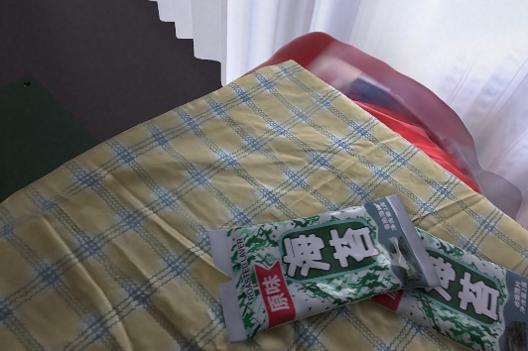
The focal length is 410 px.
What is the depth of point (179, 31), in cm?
128.9
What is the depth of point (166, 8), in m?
1.306
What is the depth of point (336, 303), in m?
0.271
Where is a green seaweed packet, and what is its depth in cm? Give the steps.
Pixel: (269, 256)
Endpoints: (219, 287), (423, 246)
Size in pixels = sqrt((423 - 219)**2 + (287 - 246)**2) = 208 px
Real size ~ 14.7 cm
Depth = focal length * real size / size in pixels = 410 * 14.7 / 208 = 29.0 cm
